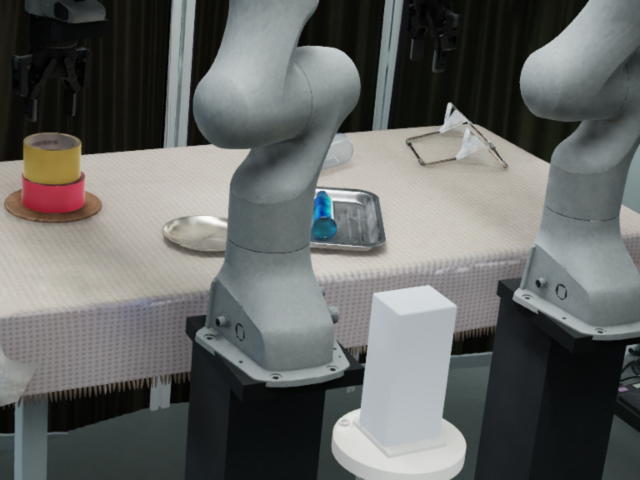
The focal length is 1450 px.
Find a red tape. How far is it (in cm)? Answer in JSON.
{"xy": [73, 192], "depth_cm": 232.3}
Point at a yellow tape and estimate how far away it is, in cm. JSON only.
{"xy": [55, 163], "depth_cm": 229.5}
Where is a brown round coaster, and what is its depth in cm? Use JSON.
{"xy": [25, 212], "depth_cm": 230.9}
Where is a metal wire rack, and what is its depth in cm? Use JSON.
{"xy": [457, 121], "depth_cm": 288.2}
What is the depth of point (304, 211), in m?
1.857
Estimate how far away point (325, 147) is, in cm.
185.1
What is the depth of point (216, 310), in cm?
191.4
